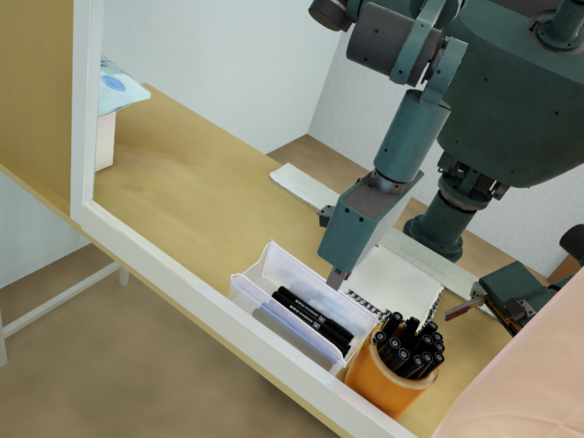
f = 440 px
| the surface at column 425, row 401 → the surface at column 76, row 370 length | 106.8 centimetres |
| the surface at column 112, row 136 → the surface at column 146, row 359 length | 83.6 centimetres |
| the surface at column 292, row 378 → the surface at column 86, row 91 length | 46.5 centimetres |
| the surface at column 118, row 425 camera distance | 124.7 centimetres |
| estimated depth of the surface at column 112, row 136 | 82.5 centimetres |
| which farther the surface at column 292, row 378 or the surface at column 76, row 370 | The surface at column 76, row 370 |
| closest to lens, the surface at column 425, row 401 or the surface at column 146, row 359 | The surface at column 425, row 401 |
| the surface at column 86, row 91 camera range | 58.0 centimetres |
